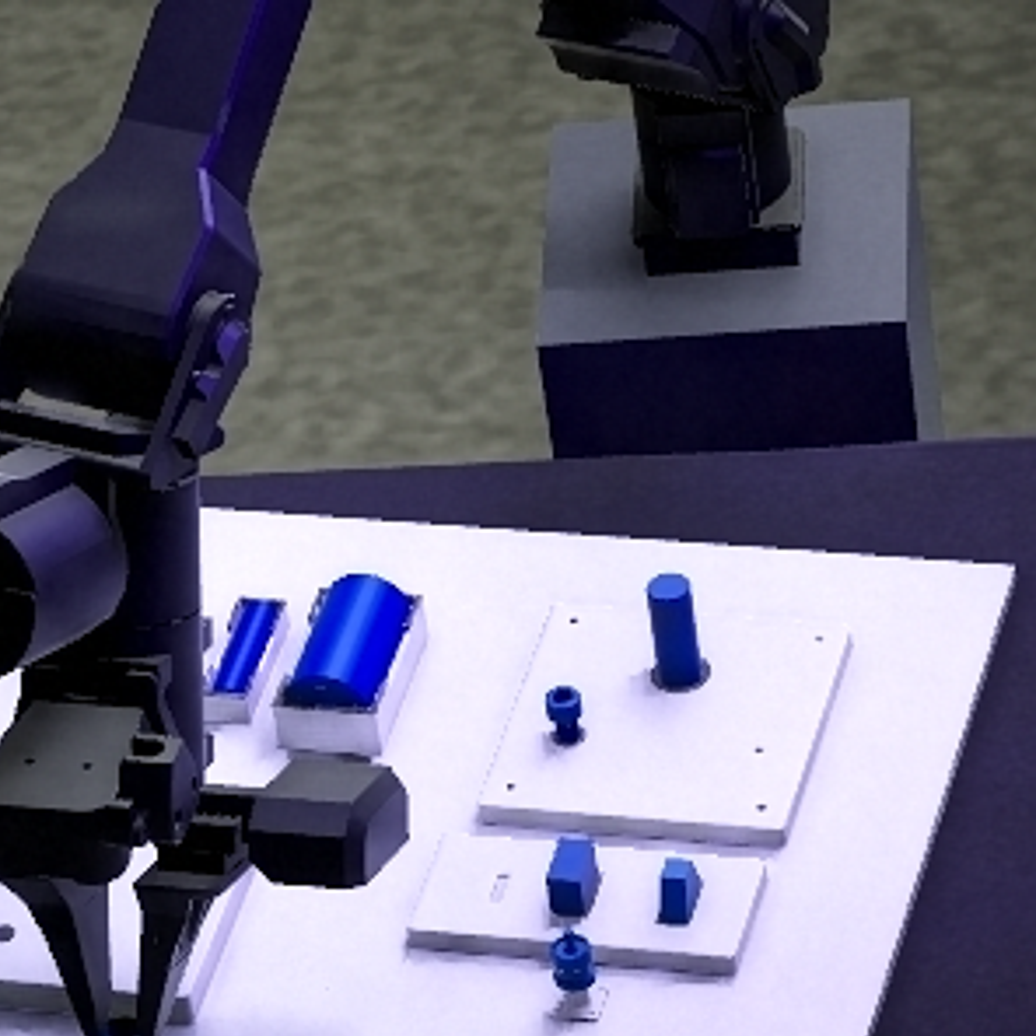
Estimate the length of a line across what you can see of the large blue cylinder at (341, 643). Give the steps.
Physical size: about 3.1 cm
Opposite edges: (312, 631), (391, 663)
Size in pixels = sqrt((391 - 312)^2 + (663 - 631)^2) = 85 px
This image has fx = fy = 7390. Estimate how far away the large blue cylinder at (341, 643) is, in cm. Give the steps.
Depth = focal length * physical size / size in pixels = 7390 * 3.1 / 85 = 269.5 cm
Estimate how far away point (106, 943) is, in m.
2.521
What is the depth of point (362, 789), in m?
2.452
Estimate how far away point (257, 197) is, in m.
4.353
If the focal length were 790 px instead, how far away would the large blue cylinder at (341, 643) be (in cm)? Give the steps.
Depth = focal length * physical size / size in pixels = 790 * 3.1 / 85 = 28.8 cm
